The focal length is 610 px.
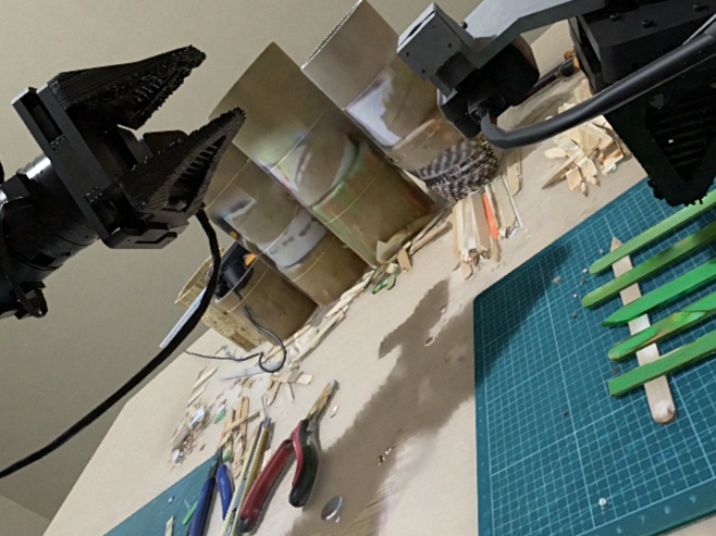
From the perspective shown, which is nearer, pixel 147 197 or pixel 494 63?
pixel 494 63

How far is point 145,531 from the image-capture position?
0.642 metres

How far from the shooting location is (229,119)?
1.181 feet

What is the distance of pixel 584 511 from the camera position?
0.775 feet

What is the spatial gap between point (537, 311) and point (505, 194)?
17.5 centimetres

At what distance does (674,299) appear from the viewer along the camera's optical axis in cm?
27.3

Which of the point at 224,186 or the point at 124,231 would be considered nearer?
the point at 124,231

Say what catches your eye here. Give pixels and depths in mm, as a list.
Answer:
- red handled pliers (308, 461): 435 mm
- blue nippers (221, 475): 563 mm

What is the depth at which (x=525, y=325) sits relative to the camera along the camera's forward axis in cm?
35.6

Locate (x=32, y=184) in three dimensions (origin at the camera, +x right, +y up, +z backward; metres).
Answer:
(-0.186, 0.047, -0.365)

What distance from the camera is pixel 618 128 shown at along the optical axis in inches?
9.37

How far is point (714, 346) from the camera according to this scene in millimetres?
236

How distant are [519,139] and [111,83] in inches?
10.12

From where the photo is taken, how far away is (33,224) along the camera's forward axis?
14.44 inches

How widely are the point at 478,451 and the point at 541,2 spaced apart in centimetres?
21.4

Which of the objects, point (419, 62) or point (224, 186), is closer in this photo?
point (419, 62)

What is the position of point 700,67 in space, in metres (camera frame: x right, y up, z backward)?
(0.115, 0.067, -0.200)

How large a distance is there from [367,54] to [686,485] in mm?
408
